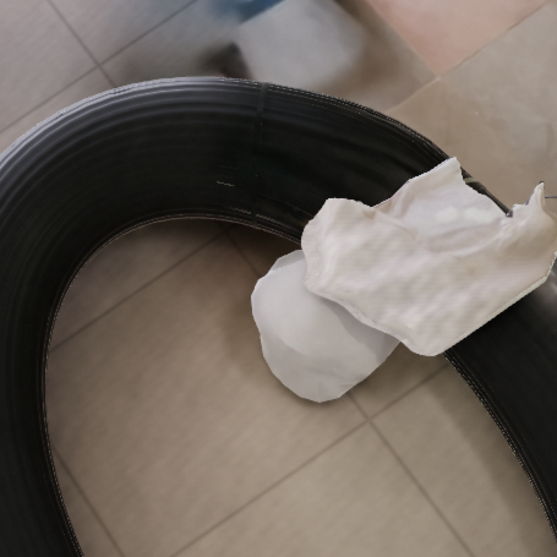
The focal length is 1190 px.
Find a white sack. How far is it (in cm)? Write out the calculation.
Position in the image: (334, 285)
Edge pixels: (259, 330), (546, 205)
Apparent span = sqrt((546 - 259)^2 + (330 - 205)^2) = 313 px
Actual span ≈ 57.7 cm
Depth = focal length * actual span / apparent span = 1190 * 57.7 / 313 = 219.4 cm
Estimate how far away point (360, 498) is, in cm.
234.4
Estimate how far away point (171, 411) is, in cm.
245.7
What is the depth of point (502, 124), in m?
2.525
